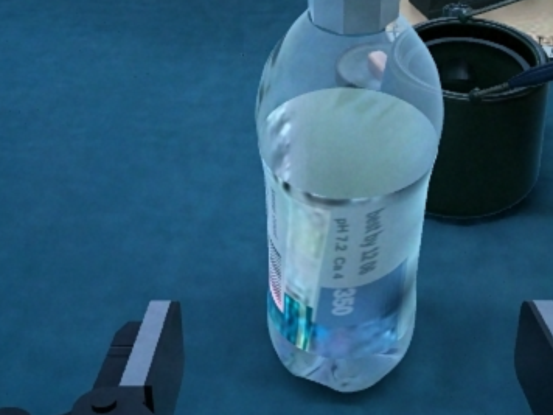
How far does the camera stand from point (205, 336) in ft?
1.048

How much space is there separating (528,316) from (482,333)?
143mm

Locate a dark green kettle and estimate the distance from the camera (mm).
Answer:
(471, 72), 390 mm

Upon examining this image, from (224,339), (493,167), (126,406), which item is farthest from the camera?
(493,167)

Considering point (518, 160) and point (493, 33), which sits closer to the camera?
point (518, 160)

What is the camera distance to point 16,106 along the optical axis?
0.450 meters

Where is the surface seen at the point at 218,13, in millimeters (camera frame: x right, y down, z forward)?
(-41, -136, 526)

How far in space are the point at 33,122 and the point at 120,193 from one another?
88 mm

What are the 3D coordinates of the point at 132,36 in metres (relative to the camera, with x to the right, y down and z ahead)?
(-0.097, -0.115, 0.506)

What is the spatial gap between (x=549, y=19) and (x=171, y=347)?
0.407 metres

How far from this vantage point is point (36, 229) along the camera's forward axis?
1.220ft

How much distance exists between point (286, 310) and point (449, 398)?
79mm

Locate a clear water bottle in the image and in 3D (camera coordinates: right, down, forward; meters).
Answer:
[365, 191], at (0.026, -0.005, 0.216)

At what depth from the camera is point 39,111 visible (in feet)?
1.462

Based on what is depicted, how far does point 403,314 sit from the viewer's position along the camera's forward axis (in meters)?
0.271

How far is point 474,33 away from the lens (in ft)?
1.234

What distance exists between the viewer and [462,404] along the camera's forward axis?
0.952 ft

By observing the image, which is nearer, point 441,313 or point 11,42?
point 441,313

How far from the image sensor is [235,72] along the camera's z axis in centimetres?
47.0
